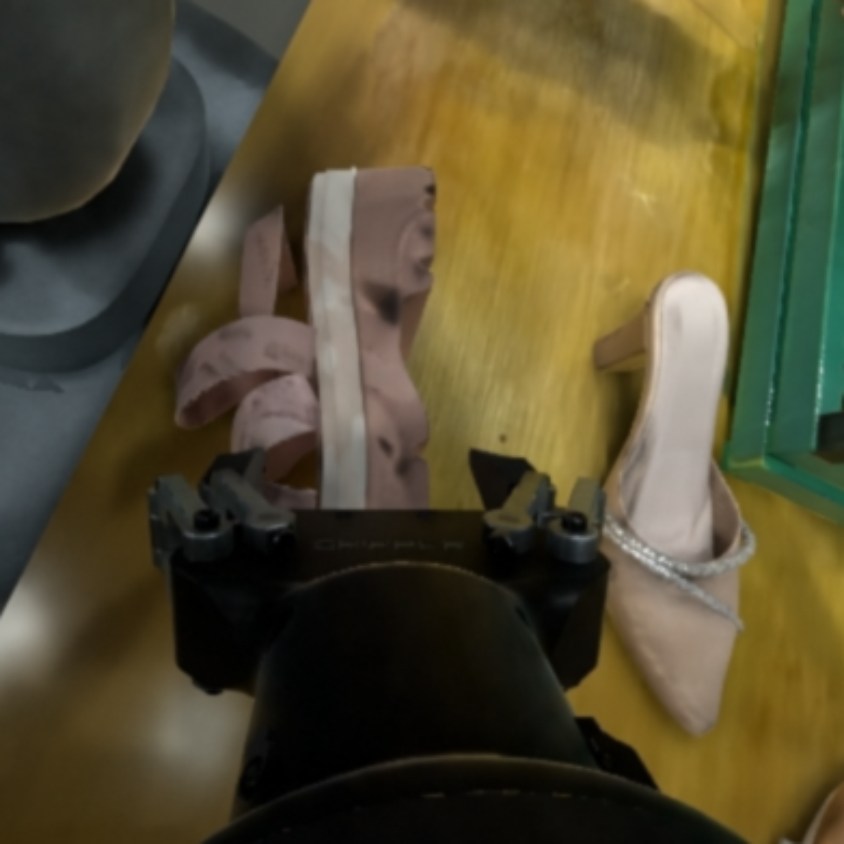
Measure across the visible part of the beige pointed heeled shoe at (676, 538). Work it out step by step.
True span ≈ 25.5 cm
Opposite edges: (649, 298), (699, 735)
Apparent span = √((699 - 649)² + (735 - 298)²) = 440 px
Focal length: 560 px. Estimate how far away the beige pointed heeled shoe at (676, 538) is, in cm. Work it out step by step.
Depth = focal length × true span / apparent span = 560 × 25.5 / 440 = 32.5 cm
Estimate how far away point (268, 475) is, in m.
0.293
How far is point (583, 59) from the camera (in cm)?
45.0
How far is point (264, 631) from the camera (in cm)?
9.8
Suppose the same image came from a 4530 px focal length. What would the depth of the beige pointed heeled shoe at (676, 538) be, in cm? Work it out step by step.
Depth = focal length × true span / apparent span = 4530 × 25.5 / 440 = 262.5 cm
